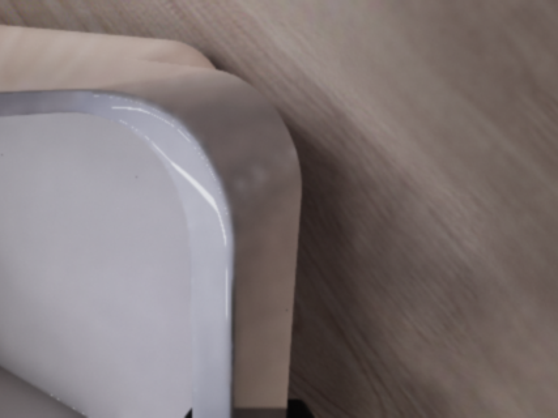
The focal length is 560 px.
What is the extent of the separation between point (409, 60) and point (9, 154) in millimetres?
119

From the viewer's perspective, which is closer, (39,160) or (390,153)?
(390,153)

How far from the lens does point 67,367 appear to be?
0.183 metres

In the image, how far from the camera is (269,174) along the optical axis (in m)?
0.067

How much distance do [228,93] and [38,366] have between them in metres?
0.162

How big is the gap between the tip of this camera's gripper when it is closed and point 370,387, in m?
0.036

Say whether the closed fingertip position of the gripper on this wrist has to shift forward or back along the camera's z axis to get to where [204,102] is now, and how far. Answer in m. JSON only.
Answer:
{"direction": "back", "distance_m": 0.045}

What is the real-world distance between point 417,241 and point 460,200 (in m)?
0.012

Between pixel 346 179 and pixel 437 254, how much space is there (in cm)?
2.3

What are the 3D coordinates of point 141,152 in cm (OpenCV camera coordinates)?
(-3.3, -1.4, 13.5)

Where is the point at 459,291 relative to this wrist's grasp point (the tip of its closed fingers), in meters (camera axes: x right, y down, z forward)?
(0.041, -0.025, 0.005)

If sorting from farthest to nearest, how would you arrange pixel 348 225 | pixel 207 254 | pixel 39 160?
pixel 39 160, pixel 348 225, pixel 207 254

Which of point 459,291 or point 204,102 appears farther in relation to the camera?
point 459,291

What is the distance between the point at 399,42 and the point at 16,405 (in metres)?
0.172

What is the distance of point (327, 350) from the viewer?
0.442ft

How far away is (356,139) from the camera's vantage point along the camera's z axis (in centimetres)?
11.4

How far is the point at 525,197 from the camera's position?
0.332 feet

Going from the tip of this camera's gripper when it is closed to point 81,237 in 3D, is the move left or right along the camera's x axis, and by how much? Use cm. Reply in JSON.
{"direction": "left", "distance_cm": 5.0}

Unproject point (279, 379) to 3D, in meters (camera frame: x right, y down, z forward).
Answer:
(0.000, 0.025, 0.084)

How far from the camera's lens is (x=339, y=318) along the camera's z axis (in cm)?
13.0

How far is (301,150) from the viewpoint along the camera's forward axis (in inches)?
4.75

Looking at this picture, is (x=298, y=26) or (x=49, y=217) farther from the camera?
(x=49, y=217)

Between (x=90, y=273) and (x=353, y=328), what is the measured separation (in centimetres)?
7.9

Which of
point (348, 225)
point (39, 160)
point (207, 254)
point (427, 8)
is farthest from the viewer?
point (39, 160)

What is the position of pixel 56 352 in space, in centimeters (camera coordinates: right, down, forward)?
(-7.3, 4.7, 18.3)

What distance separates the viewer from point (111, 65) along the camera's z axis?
7.4 cm

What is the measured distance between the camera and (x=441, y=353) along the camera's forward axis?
0.393ft
